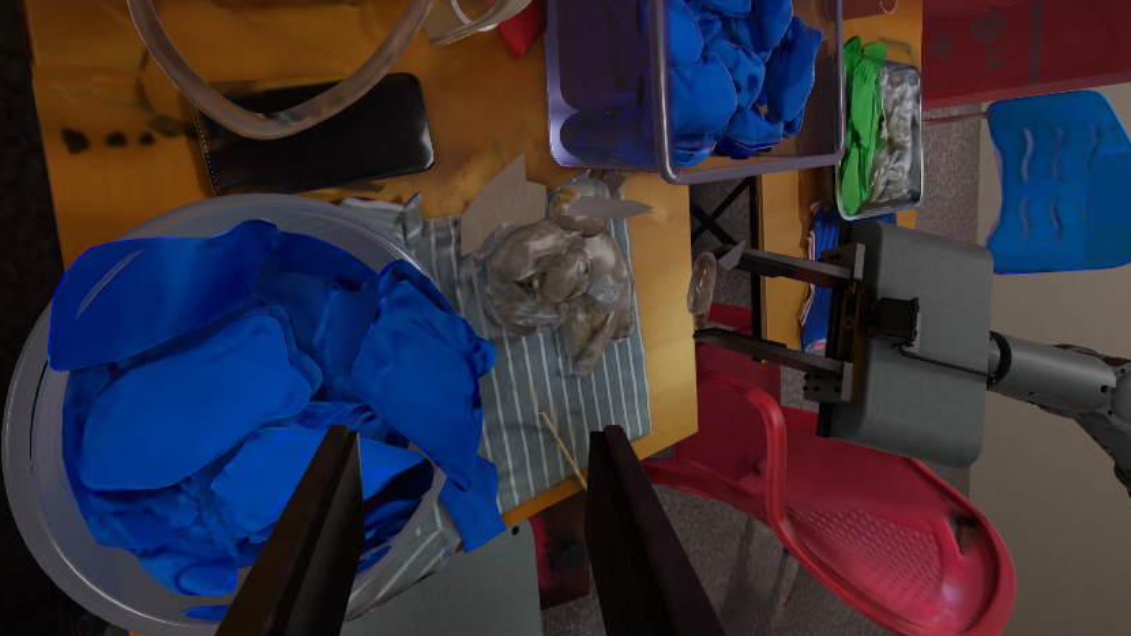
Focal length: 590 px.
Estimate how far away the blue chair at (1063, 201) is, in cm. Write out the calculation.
Real size ≈ 39.6 cm
Edge pixels: (1013, 98), (1096, 269)
Apparent size = sqrt((1096 - 1013)^2 + (269 - 98)^2) = 190 px
Distance = focal length * real size / apparent size = 590 * 39.6 / 190 = 123.0 cm
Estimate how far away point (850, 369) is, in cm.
38.7
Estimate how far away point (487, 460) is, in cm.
51.7
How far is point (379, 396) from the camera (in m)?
0.371
